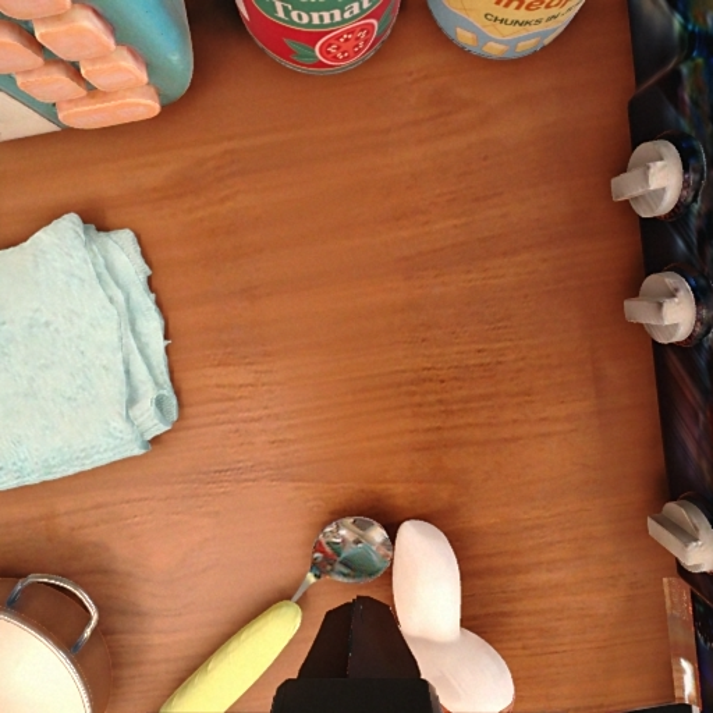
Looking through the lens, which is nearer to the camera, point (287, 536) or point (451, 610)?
point (451, 610)

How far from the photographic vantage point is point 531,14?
0.575 ft

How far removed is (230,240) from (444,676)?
0.19 m

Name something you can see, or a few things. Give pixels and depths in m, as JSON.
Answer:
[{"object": "spoon", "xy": [252, 652], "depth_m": 0.219}]

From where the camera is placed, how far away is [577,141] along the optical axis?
0.691 feet

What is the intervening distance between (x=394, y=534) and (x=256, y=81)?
202mm

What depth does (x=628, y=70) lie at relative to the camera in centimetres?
20.8

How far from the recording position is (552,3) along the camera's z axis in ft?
0.56

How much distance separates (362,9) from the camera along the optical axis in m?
0.17

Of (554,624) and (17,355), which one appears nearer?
(17,355)

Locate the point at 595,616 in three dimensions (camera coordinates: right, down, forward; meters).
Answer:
(0.109, 0.118, 0.232)

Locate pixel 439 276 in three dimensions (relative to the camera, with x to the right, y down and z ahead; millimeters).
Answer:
(35, -34, 217)

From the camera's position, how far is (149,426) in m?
0.21

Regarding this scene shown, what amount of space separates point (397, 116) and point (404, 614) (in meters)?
0.20

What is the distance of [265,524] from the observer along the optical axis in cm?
22.8

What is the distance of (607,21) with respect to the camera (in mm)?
206

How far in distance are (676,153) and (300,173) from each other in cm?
13.9
